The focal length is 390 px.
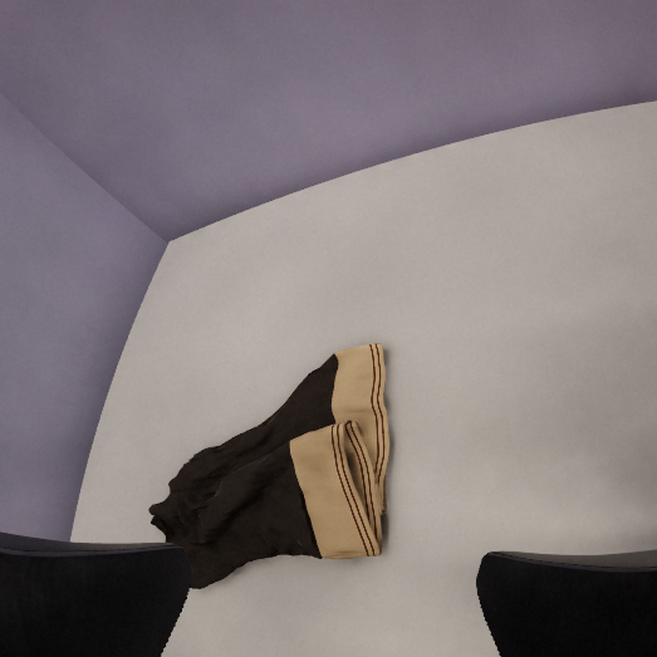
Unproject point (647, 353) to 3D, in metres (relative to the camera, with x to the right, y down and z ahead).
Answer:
(0.204, 0.022, 0.188)

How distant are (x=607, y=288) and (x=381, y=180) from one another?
0.272 meters

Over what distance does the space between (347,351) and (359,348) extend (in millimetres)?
11

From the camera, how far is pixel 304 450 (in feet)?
0.860

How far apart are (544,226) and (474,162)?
0.380 ft

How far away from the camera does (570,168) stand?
275 millimetres

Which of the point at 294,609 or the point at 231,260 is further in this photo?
the point at 231,260

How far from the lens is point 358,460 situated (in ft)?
0.865

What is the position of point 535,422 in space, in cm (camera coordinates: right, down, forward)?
(13.1, 6.3, 21.7)

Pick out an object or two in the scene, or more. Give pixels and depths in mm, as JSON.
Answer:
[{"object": "dark grey underwear", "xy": [216, 499], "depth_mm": 295}]

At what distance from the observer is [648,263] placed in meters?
0.207

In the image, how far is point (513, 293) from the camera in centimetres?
26.5

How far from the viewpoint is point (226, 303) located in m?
0.461

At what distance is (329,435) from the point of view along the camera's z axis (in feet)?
0.864

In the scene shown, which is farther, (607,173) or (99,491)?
(99,491)

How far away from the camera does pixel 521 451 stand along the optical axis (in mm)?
215

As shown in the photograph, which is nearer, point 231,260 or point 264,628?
point 264,628

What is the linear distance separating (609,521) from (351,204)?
1.267 ft
